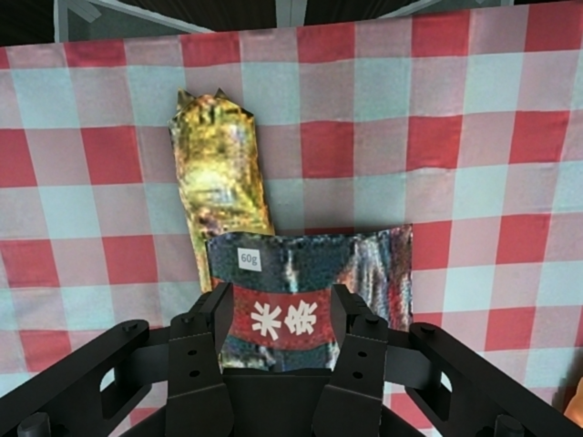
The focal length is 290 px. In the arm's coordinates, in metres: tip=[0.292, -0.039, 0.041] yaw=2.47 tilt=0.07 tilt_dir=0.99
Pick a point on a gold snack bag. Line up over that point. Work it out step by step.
Gold snack bag: at (207, 141)
Spot straight below the gripper: (283, 266)
Gap right in the image ≈ -0.052 m
Gap up in the image ≈ 0.083 m
Image right, in the arm's axes = (cos(yaw), sin(yaw)) = (cos(2.47), sin(2.47)) = (-0.783, 0.622)
Image up, in the arm's axes = (-sin(yaw), cos(yaw)) = (-0.622, -0.783)
Move = gap right · image right + gap up · image up = -0.052 · (-0.783, 0.622) + 0.083 · (-0.622, -0.783) = (-0.011, -0.097) m
New position = tip + move = (0.292, -0.039) + (-0.011, -0.097) = (0.281, -0.136) m
Length of the move = √((-0.011)² + (-0.097)²) = 0.098 m
Lined up already (within 0.02 m)? 0.098 ≥ 0.02, so no
